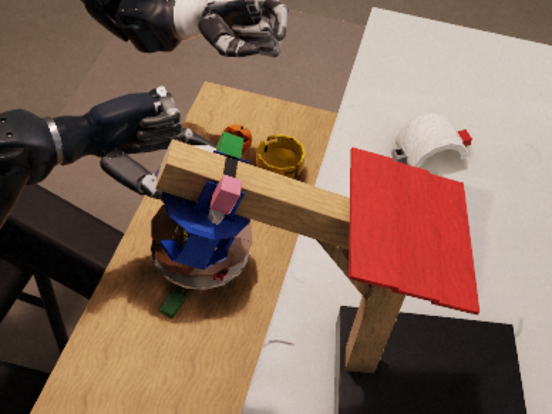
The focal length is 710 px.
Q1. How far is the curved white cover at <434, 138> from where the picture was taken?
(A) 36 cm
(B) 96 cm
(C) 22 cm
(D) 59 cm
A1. B

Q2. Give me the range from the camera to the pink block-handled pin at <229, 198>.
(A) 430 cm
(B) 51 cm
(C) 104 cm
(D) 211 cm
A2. B

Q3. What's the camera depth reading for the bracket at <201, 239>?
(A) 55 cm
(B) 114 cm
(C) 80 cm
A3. A

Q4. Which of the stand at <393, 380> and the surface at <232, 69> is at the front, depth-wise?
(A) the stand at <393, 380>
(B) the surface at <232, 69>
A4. A

